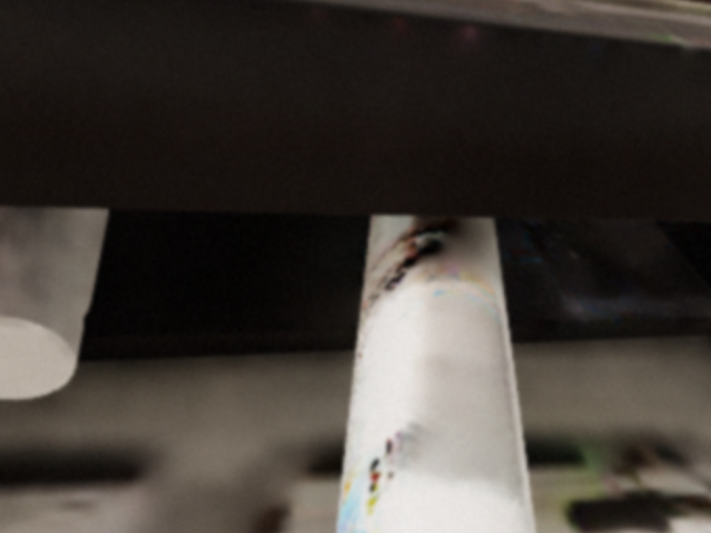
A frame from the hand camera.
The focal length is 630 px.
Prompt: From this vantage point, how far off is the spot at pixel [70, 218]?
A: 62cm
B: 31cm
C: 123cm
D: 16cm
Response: D

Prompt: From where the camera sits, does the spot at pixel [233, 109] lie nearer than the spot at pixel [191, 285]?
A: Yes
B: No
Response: A

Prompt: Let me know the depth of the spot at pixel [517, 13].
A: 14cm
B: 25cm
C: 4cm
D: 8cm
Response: D

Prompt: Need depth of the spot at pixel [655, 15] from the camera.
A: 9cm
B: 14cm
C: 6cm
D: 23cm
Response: A

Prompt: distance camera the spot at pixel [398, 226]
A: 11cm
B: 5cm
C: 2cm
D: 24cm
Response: A

